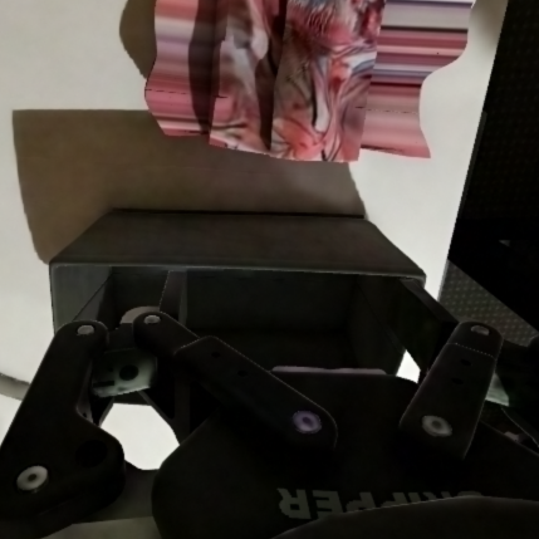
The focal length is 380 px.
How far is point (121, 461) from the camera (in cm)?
7.1
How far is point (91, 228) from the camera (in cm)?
34.7
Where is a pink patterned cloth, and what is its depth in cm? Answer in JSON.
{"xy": [255, 35], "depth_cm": 23.6}
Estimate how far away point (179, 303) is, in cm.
12.8
